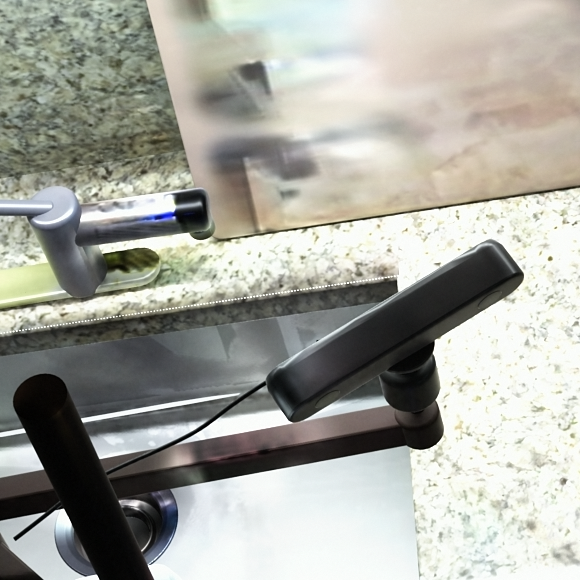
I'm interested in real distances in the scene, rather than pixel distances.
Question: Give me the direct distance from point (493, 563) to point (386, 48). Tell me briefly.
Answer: Looks like 1.4 ft.

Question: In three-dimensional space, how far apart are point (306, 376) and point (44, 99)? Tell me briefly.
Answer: It comes to 2.3 ft.

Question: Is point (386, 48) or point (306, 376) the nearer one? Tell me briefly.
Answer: Point (306, 376) sits closer.

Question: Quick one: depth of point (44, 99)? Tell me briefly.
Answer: The camera is 6.7 ft from point (44, 99).

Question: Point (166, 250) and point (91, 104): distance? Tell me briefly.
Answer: I'd say 0.5 ft.

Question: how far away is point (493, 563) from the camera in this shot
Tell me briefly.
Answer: I'd estimate 5.9 ft.

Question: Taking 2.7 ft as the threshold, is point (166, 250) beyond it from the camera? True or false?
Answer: True.

